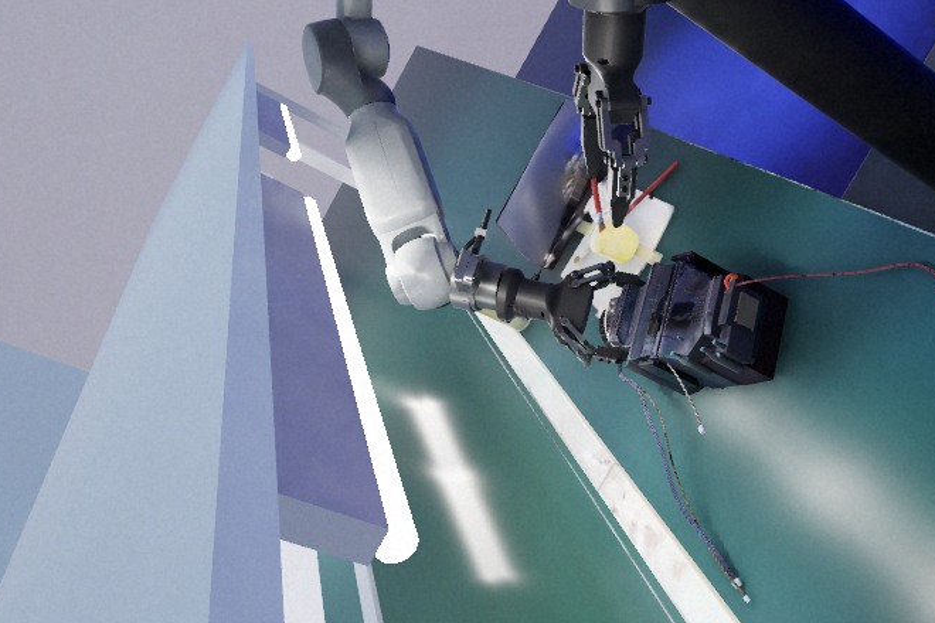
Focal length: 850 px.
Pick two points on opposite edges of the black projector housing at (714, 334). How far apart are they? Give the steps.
Physical size ≈ 20.5 cm
Endpoints: (622, 292), (776, 363)
Size in the image = √((776 - 622)² + (363 - 292)²) = 170 px
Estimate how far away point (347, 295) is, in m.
2.580
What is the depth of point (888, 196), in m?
1.443
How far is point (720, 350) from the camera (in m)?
0.868
